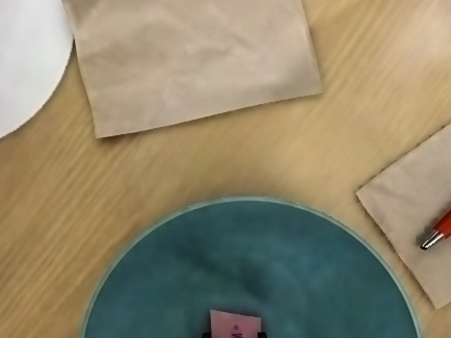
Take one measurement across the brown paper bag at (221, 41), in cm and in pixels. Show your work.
Actual size ≈ 16.7 cm
Opposite edges: (80, 69), (307, 24)
Apparent size = sqrt((307 - 80)^2 + (69 - 24)^2) = 231 px
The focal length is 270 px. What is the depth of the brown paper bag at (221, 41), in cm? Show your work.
Depth = focal length * actual size / apparent size = 270 * 16.7 / 231 = 19.5 cm
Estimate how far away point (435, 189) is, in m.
0.195
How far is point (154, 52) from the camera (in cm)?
19.5
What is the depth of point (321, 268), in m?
0.185
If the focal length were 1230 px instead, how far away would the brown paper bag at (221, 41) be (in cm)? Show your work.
Depth = focal length * actual size / apparent size = 1230 * 16.7 / 231 = 88.9 cm
